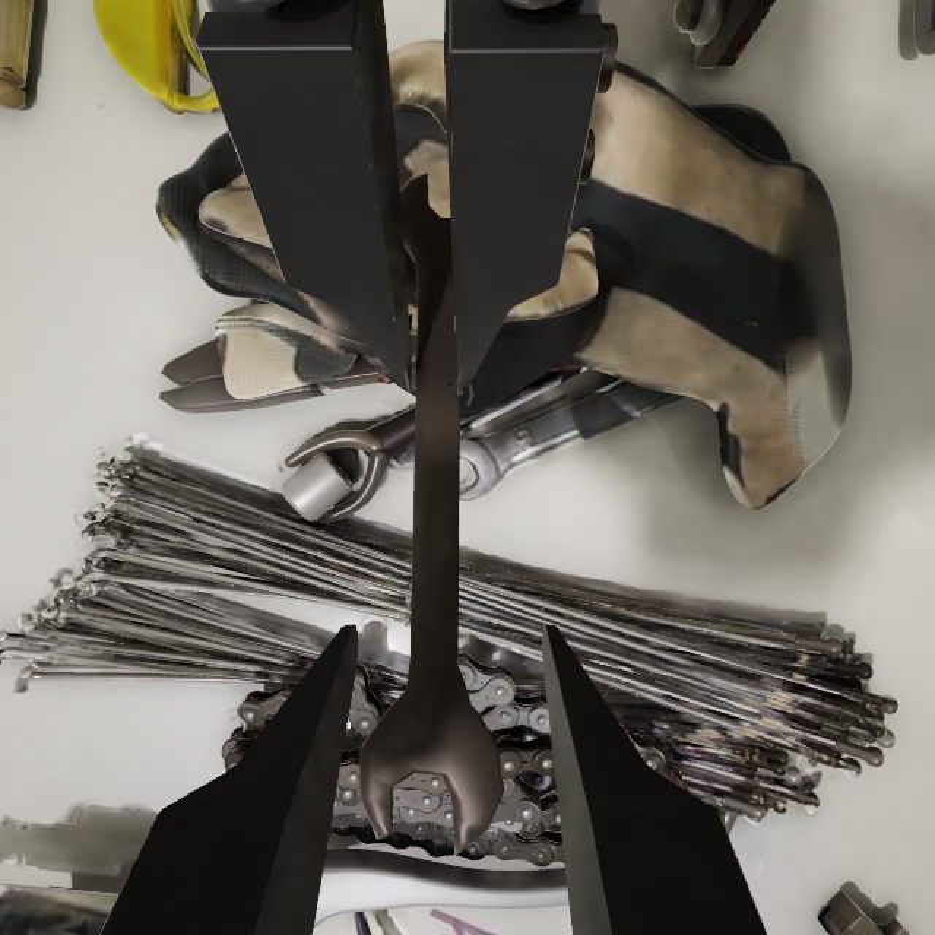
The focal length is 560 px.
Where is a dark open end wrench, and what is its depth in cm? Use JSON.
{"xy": [415, 726], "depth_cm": 8.8}
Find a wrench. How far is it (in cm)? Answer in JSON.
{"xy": [382, 444], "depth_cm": 19.6}
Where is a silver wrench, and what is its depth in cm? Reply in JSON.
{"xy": [520, 447], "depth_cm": 20.3}
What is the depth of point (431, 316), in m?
0.102
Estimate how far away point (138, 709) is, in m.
0.210
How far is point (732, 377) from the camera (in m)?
0.171
